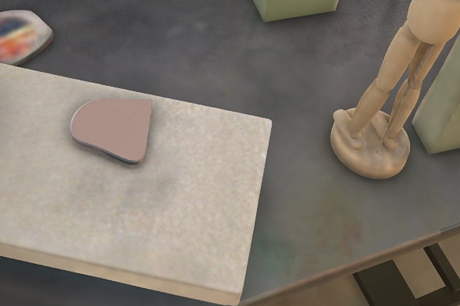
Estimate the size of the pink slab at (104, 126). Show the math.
True span ≈ 5.7 cm
Opposite edges: (71, 121), (148, 133)
Span in pixels = √((148 - 71)² + (133 - 121)²) = 78 px
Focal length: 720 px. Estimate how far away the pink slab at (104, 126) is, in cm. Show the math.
Depth = focal length × true span / span in pixels = 720 × 5.7 / 78 = 52.6 cm
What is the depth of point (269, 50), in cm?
71.8
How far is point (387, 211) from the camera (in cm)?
63.4
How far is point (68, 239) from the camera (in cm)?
48.8
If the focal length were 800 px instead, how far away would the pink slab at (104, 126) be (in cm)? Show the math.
Depth = focal length × true span / span in pixels = 800 × 5.7 / 78 = 58.5 cm
